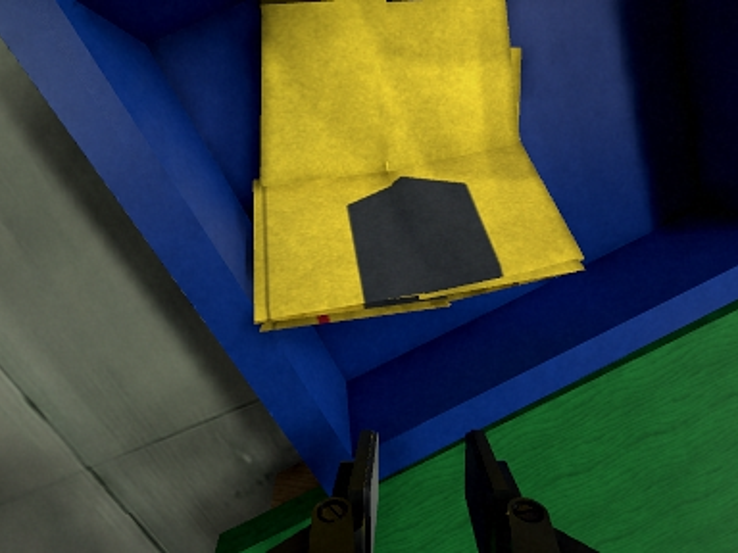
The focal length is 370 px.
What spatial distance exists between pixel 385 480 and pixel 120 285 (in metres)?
0.199

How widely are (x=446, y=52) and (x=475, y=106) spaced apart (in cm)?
3.2

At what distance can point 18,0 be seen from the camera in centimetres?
13.3

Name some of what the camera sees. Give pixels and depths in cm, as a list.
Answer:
- shorts [360, 102]: 20.0 cm

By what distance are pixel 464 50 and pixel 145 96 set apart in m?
0.158

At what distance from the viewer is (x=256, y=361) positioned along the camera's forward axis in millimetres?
180

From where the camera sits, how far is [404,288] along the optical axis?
0.170 meters

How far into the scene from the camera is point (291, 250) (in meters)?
0.182

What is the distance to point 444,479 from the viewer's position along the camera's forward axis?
0.725 feet

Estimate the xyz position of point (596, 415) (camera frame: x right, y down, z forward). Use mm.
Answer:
(143, 87, 220)

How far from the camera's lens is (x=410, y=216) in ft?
0.624

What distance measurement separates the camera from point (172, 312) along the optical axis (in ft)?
0.819

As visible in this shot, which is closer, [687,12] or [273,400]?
[273,400]

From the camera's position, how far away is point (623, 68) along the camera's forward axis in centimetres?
22.6

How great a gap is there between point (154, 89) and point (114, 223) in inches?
3.47

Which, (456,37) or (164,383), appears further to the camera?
(164,383)

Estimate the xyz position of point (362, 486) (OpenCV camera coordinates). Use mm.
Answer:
(-2, 68, 120)
